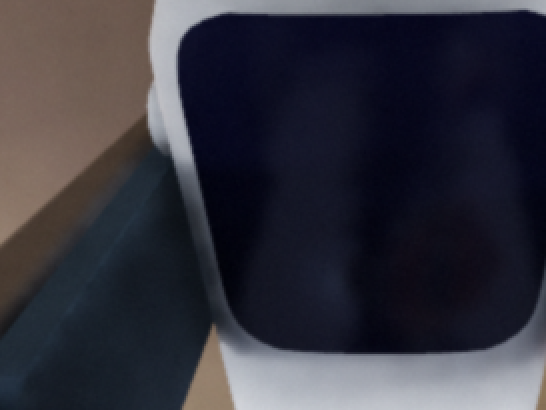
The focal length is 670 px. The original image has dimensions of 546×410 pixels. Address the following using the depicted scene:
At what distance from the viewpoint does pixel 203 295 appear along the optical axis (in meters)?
0.073

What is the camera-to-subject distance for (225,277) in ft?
0.208

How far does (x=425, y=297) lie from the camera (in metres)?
0.059

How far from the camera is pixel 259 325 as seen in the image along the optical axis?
66 millimetres

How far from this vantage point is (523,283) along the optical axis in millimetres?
58

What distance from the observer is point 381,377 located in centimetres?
6.8

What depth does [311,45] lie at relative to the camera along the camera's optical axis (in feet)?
0.151

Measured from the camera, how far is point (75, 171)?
15.9 centimetres

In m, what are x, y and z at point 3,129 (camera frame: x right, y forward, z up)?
(-0.057, 0.156, 0.017)

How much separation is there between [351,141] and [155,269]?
2.1 cm

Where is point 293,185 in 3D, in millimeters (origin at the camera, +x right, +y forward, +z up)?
(2, 53, 2)

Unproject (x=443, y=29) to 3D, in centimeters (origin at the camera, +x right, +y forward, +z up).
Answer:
(1.2, 4.4, 1.2)

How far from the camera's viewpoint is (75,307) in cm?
4.5
